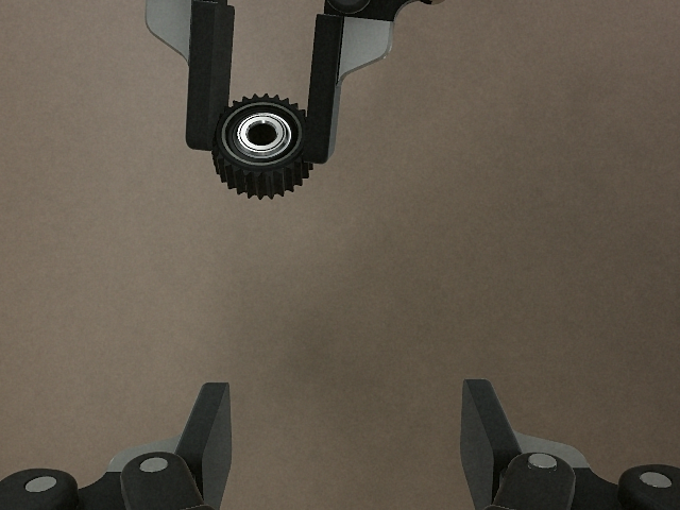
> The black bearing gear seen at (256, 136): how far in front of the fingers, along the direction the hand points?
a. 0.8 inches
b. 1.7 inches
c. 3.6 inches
b
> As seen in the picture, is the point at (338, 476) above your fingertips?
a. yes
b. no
b
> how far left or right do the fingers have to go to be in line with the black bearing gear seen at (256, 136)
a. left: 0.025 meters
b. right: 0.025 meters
a
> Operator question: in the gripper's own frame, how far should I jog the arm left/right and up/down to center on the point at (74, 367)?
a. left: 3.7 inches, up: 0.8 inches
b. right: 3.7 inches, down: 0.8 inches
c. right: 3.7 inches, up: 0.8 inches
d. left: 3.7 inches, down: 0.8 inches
d
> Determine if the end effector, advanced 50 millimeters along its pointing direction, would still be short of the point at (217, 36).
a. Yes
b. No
b
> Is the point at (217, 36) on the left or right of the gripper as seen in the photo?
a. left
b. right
a
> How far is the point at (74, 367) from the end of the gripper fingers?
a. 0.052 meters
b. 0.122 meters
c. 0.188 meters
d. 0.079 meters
b
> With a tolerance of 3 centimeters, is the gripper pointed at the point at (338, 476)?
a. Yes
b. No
b
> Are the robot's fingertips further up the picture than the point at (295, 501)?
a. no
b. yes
b
